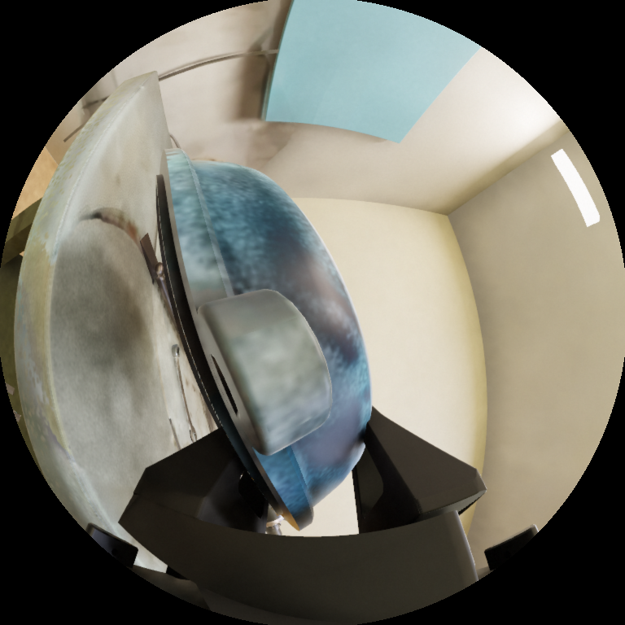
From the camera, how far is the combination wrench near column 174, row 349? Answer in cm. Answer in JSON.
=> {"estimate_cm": 28.9}
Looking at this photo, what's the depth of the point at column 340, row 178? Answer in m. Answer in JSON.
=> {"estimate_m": 1.196}
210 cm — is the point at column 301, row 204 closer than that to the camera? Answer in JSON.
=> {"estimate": true}
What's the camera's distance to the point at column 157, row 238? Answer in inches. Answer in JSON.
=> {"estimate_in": 10.4}
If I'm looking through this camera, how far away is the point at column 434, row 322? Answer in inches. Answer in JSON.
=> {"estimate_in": 57.6}
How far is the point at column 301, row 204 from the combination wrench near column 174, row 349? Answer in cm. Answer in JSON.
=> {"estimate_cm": 131.5}
